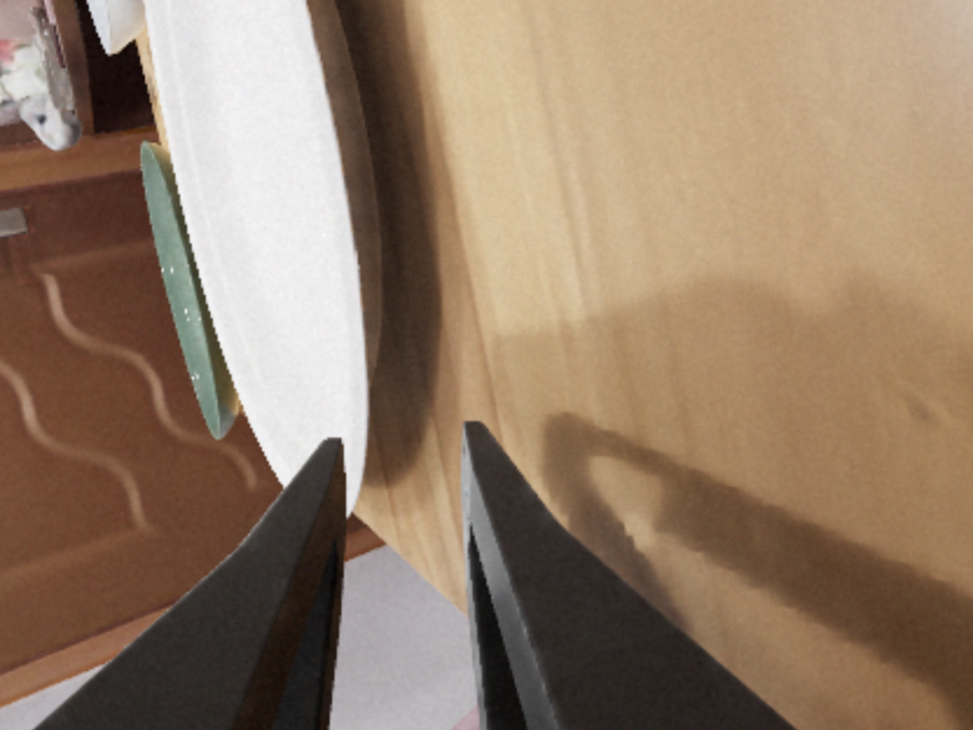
Q1. How far in the gripper's pointing direction does the large white plate at <288, 361> lie beyond the fingertips? I need it in centimetres.
A1. approximately 14.3 centimeters

Q2. How far ahead, along the approach direction, is point <532, 178> from the gripper fingers? I need it in centimetres.
A2. approximately 1.2 centimeters

Q3. what move, relative to the hand itself, reaches point <246, 113>
I need it in centimetres.
A3. left: 5.8 centimeters; up: 0.7 centimeters; forward: 16.8 centimeters

Q4. left or right of the gripper, point <532, 178>?
A4. right

